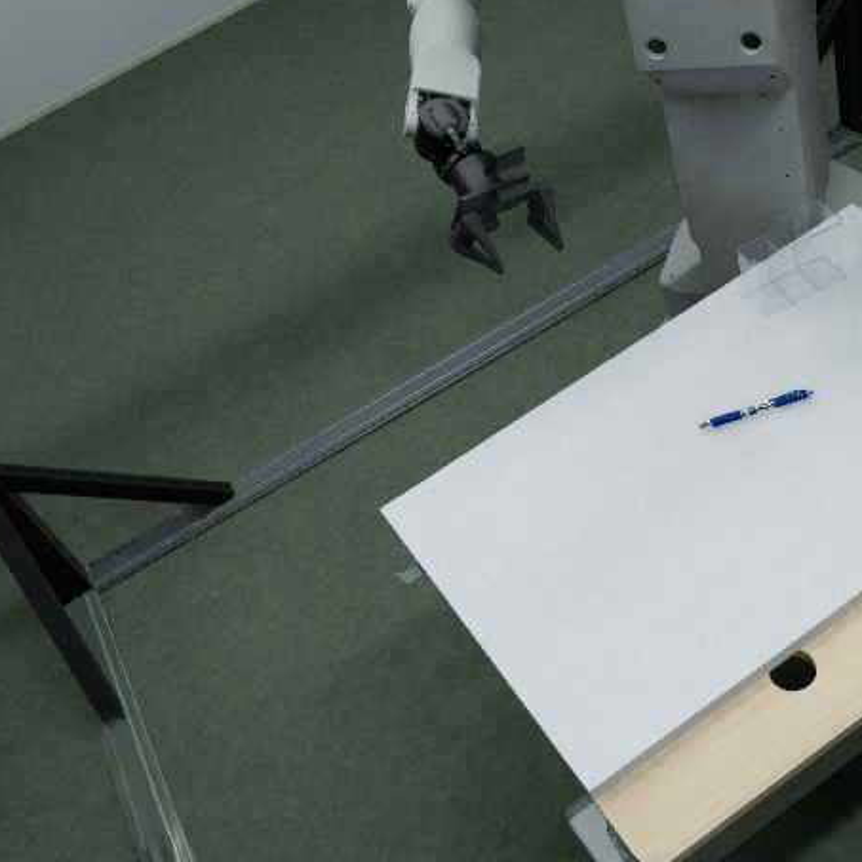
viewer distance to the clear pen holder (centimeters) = 155
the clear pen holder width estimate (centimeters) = 14
